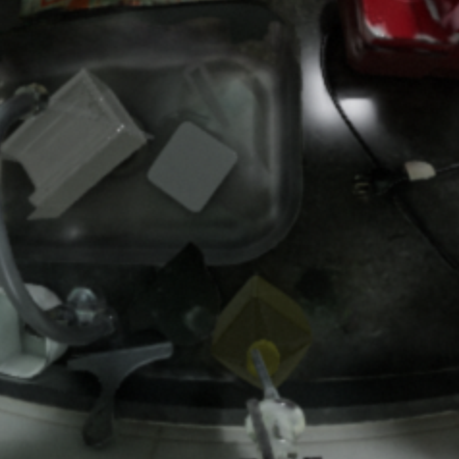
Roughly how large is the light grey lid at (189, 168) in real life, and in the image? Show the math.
Physical size ≈ 10.7 cm
Edges: (170, 196), (212, 136)
Size in the image = √((212 − 170)² + (196 − 136)²) = 73 px
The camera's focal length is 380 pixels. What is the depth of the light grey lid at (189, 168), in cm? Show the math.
Depth = focal length × physical size ÷ size in the image = 380 × 10.7 ÷ 73 = 55.7 cm
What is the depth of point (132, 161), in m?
0.555
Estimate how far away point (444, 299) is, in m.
0.408
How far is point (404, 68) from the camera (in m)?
0.364
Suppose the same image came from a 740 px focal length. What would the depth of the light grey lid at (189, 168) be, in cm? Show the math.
Depth = focal length × physical size ÷ size in the image = 740 × 10.7 ÷ 73 = 108.5 cm
